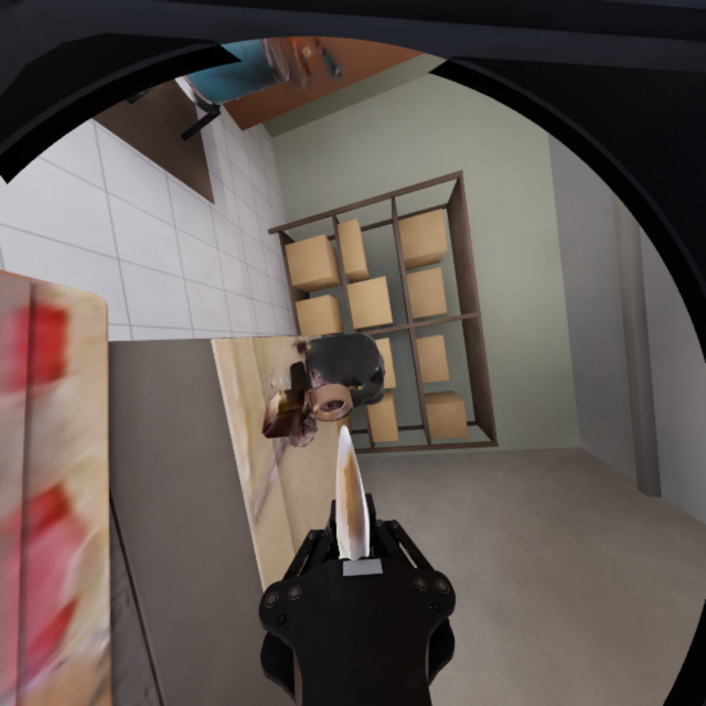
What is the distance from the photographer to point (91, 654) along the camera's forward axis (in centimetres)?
19.1

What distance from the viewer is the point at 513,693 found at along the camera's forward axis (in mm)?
900

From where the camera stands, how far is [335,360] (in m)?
0.687

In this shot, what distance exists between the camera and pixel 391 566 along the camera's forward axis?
0.111 metres

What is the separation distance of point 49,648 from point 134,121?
6.357ft

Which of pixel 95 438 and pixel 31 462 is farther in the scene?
pixel 95 438

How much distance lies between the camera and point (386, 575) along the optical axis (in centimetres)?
10.7

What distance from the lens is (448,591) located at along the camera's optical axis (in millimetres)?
99

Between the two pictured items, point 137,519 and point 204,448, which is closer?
point 137,519

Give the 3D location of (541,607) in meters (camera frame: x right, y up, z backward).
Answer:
(1.009, -1.364, -1.145)

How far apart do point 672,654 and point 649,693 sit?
0.755 ft

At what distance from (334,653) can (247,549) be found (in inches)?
17.24

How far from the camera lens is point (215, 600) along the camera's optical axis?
320 mm

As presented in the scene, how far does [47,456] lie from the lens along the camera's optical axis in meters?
0.185

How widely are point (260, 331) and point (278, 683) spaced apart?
200.3cm

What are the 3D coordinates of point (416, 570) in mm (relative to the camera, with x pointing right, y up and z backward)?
(32, -111, -109)

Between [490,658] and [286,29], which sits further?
[490,658]
